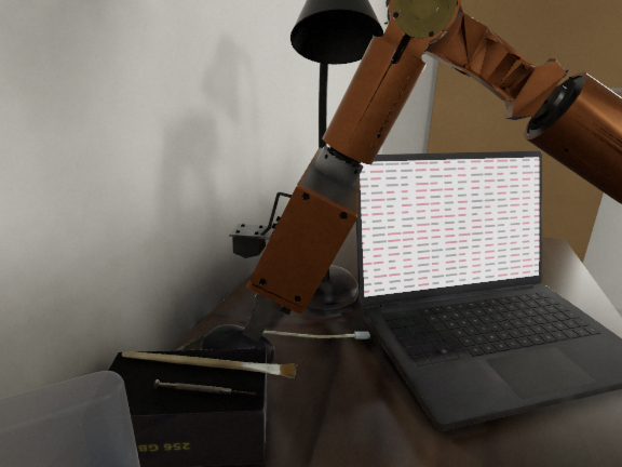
Distance of the point at (195, 339) from the lens?
A. 550 mm
B. 269 mm
C. 1125 mm
D. 2301 mm
A.
dist the wooden paint brush @ (262, 368) to the point at (503, 87)?
A. 461 mm
B. 319 mm
B.
By what amount is the white cable @ (366, 336) deeper than the thin rod @ (157, 383)?
A. 182 mm
B. 45 mm
C. 91 mm
D. 22 mm
A.
ok so the point at (418, 356) and the black laptop @ (450, 305), which one is further away from the camera in this shot
A. the black laptop @ (450, 305)
B. the point at (418, 356)
A.
How far away does the wooden paint brush @ (262, 368) sit from the point where this was shot?
A. 230 mm
B. 1242 mm
C. 404 mm
D. 708 mm
C.
From where this photo was taken, how far away is the point at (220, 177)?
A. 589 mm
B. 1235 mm
C. 281 mm
A.
